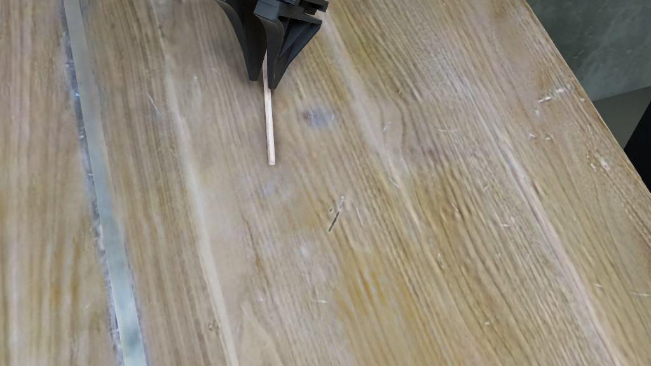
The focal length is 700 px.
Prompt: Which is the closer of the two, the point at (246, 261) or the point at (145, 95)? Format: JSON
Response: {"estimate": "point at (246, 261)"}

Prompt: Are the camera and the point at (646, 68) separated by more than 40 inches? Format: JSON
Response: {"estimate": true}

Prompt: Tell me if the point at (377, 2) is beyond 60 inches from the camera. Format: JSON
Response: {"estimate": false}

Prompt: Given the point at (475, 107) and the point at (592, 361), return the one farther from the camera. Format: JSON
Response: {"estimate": "point at (475, 107)"}

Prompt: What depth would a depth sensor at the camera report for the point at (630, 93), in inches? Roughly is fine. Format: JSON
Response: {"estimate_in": 70}

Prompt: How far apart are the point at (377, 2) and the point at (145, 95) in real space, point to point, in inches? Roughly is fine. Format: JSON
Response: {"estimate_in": 10}

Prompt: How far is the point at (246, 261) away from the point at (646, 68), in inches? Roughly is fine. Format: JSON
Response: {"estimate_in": 57}

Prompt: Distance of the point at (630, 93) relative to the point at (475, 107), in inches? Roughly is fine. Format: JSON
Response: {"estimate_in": 50}

